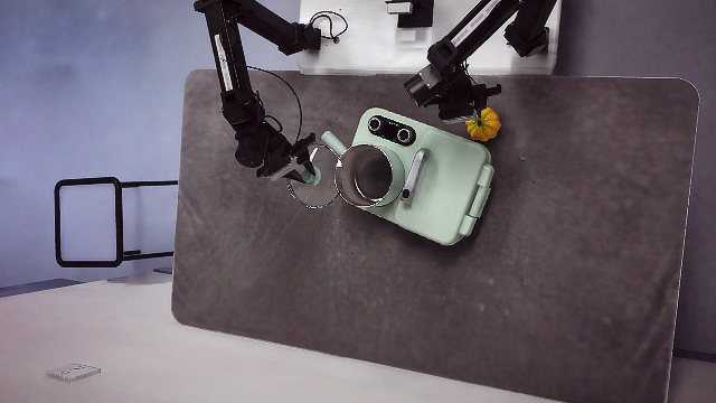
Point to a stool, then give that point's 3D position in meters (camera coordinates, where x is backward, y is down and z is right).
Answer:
[76, 199], at (-2.619, -0.007, -1.104)

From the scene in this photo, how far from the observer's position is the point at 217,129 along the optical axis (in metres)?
1.979

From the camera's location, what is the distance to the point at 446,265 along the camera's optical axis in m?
1.704

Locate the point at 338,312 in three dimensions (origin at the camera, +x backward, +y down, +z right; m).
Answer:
(-1.831, 0.305, -0.054)

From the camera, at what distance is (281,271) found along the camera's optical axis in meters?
1.901

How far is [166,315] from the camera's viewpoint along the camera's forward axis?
85.61 inches

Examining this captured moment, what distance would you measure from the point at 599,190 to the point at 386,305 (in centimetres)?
61.1

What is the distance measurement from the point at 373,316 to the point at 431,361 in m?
0.193

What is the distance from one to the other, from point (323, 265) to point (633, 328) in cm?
80.0

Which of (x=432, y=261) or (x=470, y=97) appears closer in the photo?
(x=470, y=97)

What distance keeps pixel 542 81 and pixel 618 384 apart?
731 millimetres

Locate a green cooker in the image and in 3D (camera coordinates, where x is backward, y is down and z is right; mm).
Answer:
(452, 200), at (-1603, -1, 227)

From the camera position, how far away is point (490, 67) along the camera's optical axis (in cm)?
164.6

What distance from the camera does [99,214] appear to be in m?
2.573

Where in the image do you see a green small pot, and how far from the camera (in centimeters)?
[385,179], 171.1 centimeters

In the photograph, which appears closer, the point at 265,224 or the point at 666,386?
the point at 666,386

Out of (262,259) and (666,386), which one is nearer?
(666,386)

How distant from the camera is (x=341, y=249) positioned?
1.823 metres

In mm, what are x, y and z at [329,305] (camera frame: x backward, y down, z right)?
(-1842, 285, -79)

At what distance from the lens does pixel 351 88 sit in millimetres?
1800
